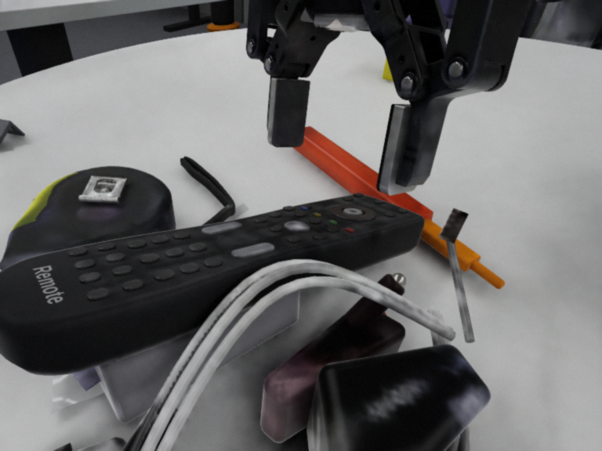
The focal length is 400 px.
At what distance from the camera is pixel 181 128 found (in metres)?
0.345

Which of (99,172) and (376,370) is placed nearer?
(376,370)

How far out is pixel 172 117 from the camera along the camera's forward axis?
36.1 cm

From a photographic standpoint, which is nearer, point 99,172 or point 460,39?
point 460,39

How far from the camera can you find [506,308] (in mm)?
210

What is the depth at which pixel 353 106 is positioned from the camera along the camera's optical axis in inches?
16.40

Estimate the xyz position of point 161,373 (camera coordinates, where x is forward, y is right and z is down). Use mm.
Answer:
(144, -51, 54)

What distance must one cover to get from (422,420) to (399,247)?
10.7 cm

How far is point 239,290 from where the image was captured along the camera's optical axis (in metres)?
0.132

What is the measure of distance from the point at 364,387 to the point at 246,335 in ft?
0.218

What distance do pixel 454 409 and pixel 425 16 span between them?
14.6 cm

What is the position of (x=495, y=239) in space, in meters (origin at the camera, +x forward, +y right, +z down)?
(0.255, 0.126, 0.009)

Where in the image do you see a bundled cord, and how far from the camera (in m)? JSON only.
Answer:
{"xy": [352, 409], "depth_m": 0.110}

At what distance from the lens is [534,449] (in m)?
0.153

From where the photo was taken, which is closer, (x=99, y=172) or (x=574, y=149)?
(x=99, y=172)

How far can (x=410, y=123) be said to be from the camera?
15.4 cm

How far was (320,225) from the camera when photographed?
18.9 centimetres

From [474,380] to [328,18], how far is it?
15.3cm
